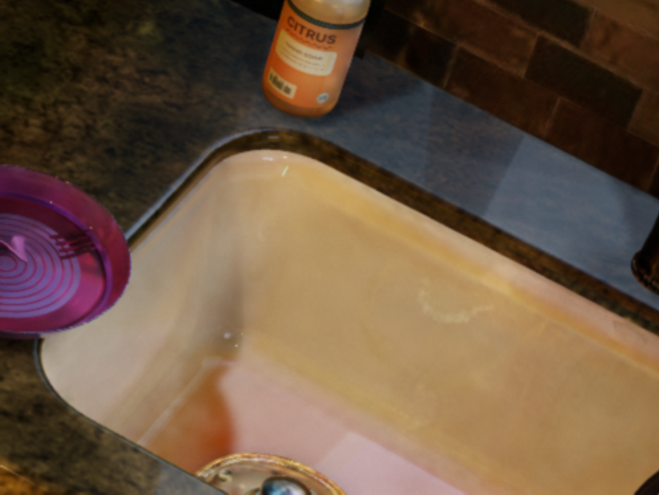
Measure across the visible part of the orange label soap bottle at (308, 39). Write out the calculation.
Actual span ≈ 6.7 cm
Edge pixels: (276, 29), (353, 54)
Span in the image = √((353 − 276)² + (54 − 29)²) = 81 px
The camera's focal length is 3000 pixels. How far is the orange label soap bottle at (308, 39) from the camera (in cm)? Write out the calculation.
Depth = focal length × actual span / span in the image = 3000 × 6.7 / 81 = 248.1 cm
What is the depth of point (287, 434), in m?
2.516
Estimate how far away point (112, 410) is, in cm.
238.7
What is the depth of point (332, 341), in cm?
254.2
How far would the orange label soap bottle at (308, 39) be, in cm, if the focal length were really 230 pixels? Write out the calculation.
Depth = focal length × actual span / span in the image = 230 × 6.7 / 81 = 19.0 cm
